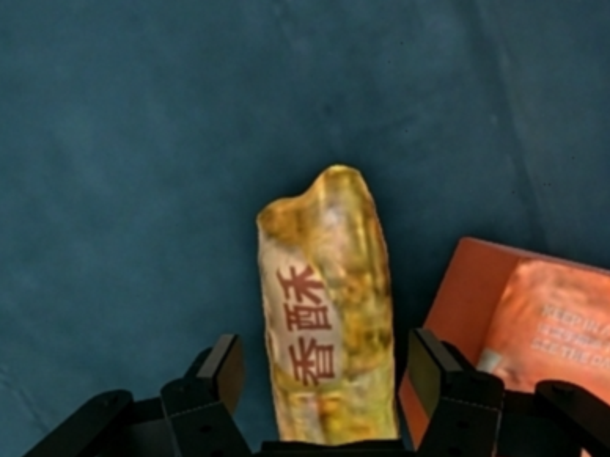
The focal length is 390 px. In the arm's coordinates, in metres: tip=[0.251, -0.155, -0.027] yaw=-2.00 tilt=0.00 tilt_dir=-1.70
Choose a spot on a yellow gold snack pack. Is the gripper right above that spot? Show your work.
Yellow gold snack pack: at (332, 330)
Spot straight below the gripper: (324, 349)
Error right in the picture ≈ 0.004 m
Error up in the picture ≈ 0.008 m
Picture right, in the arm's axes = (cos(yaw), sin(yaw)) = (cos(-2.00), sin(-2.00)) = (-0.416, -0.909)
Picture up, in the arm's axes = (-sin(yaw), cos(yaw)) = (0.909, -0.416)
Move = error right × picture right + error up × picture up = 0.004 × (-0.416, -0.909) + 0.008 × (0.909, -0.416) = (0.006, -0.007) m
Target = tip + move = (0.251, -0.155) + (0.006, -0.007) = (0.257, -0.162) m
Length of the move = √(0.006² + (-0.007)²) = 0.009 m
Lined up (within 0.02 m)? 0.009 < 0.02, so yes
